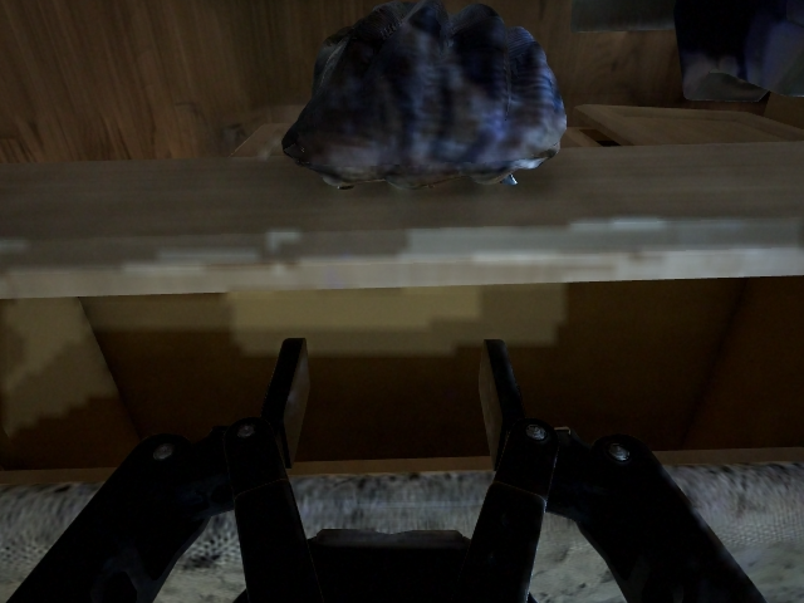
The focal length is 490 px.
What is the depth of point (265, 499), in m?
0.100
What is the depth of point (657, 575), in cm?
10.3
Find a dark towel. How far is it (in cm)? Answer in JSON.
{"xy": [484, 88], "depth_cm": 20.1}
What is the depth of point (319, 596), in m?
0.084
